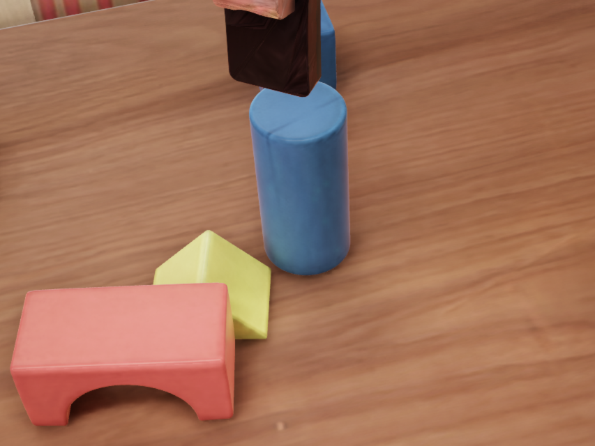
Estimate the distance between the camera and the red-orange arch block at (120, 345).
284 millimeters.

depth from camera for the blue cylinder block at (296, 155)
298 millimeters.

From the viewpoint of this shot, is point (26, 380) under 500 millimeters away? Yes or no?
Yes.

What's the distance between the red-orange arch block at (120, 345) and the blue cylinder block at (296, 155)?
75 millimeters.

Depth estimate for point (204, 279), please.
312 millimeters.

